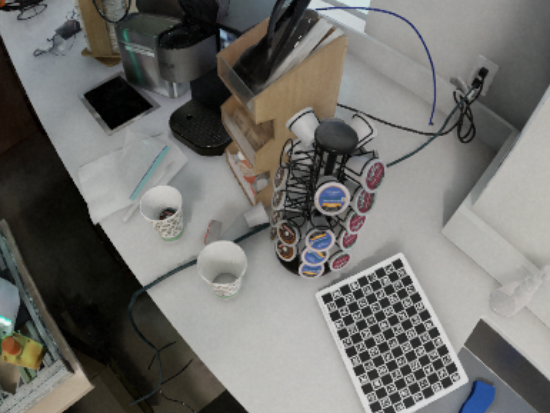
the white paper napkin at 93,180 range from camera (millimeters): 855
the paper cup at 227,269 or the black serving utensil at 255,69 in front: black serving utensil
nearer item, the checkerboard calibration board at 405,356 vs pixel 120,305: checkerboard calibration board at 405,356
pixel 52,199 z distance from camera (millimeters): 1847
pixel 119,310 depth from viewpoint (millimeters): 1524
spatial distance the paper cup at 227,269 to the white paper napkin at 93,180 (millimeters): 441
